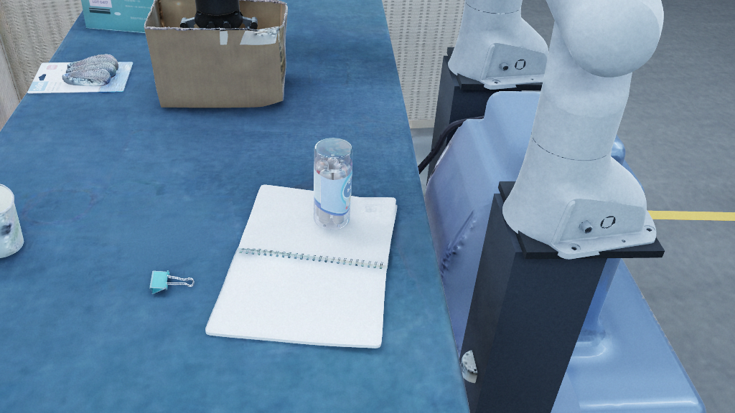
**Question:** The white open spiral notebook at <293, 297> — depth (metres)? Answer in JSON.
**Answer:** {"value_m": 0.86}

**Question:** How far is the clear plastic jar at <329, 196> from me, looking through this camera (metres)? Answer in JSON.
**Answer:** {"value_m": 0.92}

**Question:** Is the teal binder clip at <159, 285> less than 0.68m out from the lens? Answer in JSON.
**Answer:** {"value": false}

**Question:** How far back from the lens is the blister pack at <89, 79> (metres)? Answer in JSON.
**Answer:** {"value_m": 1.26}

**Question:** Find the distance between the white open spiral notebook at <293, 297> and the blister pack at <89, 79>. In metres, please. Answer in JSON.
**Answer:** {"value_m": 0.68}

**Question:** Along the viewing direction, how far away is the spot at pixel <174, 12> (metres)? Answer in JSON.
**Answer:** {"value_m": 1.25}

